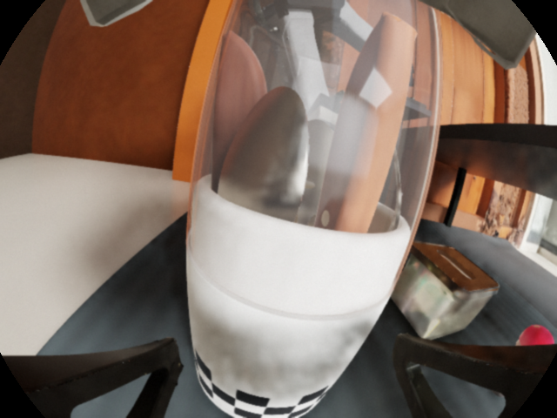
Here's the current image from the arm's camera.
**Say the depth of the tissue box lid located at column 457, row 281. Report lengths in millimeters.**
~165 mm

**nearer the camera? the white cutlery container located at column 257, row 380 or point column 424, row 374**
the white cutlery container located at column 257, row 380

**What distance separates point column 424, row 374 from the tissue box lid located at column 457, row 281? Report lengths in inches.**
~4.1 in

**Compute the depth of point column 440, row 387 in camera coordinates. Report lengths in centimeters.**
~11.6 cm

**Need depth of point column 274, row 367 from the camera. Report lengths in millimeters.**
~68 mm

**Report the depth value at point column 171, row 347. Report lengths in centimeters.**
~6.5 cm

